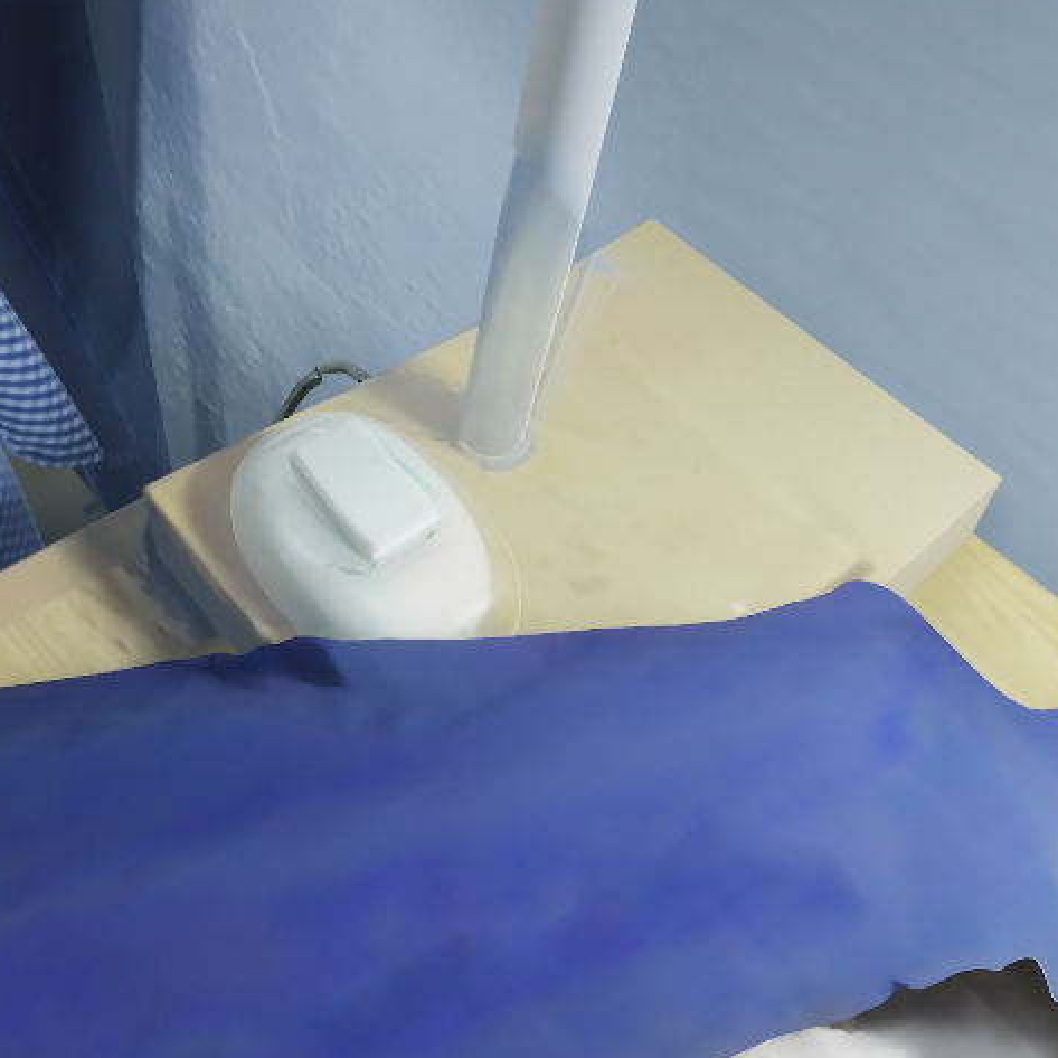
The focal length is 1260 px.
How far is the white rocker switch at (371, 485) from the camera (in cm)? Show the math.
True size: about 2.0 cm
Edges: (326, 523), (398, 464)
Apparent size = sqrt((398 - 326)^2 + (523 - 464)^2) = 93 px
Depth = focal length * true size / apparent size = 1260 * 2.0 / 93 = 27.1 cm
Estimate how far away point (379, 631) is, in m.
0.264
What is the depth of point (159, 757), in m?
0.259
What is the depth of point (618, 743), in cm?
25.6
